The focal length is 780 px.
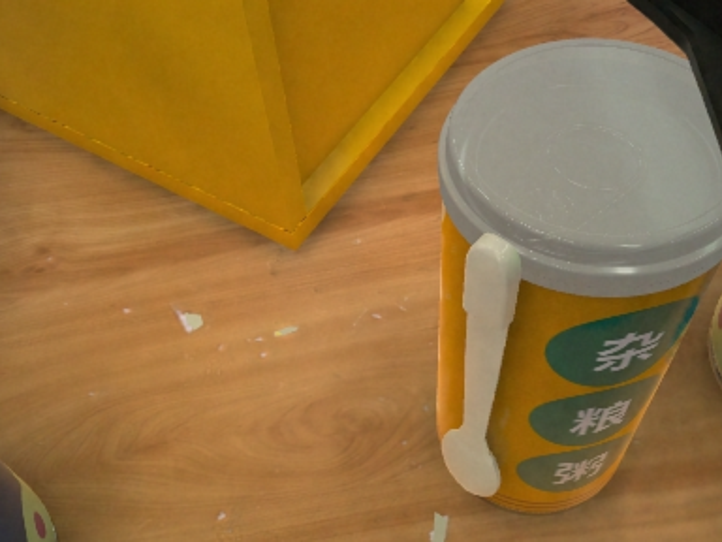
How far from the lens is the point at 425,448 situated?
28.4 cm

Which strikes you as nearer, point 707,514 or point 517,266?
point 517,266

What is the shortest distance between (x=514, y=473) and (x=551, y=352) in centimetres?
7.3

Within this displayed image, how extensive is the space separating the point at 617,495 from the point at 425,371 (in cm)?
8.0

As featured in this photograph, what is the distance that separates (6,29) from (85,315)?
133 millimetres

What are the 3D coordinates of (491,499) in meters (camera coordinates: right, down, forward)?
(0.044, 0.077, 0.263)

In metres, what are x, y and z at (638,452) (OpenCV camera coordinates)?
(0.098, 0.064, 0.278)

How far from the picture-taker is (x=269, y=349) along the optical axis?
31.3 centimetres

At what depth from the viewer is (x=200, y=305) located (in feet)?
1.08

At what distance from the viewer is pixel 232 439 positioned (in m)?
0.29

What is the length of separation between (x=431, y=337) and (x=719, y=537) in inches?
4.71

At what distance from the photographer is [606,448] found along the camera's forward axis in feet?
0.74

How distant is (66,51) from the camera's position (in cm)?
32.4

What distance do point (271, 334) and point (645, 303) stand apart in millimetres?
183

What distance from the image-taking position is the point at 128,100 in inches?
12.78

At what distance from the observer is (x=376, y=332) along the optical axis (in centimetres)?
31.5

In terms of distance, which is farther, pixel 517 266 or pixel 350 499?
pixel 350 499

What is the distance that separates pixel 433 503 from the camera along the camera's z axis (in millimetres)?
272

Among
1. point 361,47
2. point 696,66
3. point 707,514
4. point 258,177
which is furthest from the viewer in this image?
point 361,47

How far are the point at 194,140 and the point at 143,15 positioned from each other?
0.192 ft

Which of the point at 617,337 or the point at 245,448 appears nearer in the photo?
the point at 617,337

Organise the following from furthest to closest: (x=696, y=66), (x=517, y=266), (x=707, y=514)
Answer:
(x=707, y=514), (x=517, y=266), (x=696, y=66)

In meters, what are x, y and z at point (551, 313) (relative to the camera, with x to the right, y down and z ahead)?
(0.041, 0.009, 0.168)
